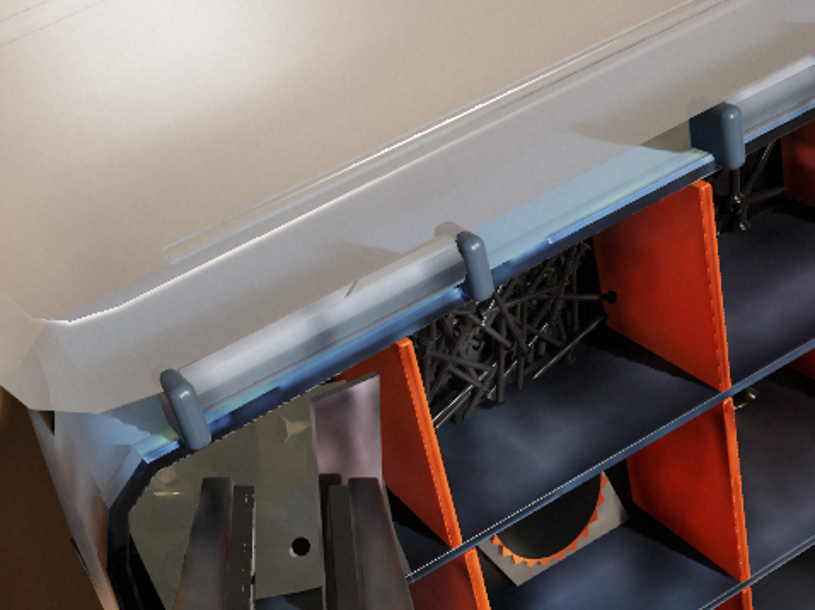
| lateral move to align with the surface at x=563, y=375 (centimetres; count right as positive) | 5 |
| pre-approach fingertip alignment for the surface at x=759, y=304 (centimetres; positive means right and up) | 9, 1 |
| the surface at x=759, y=304 ahead of fingertips along the gripper's axis (centimetres) | 7 |
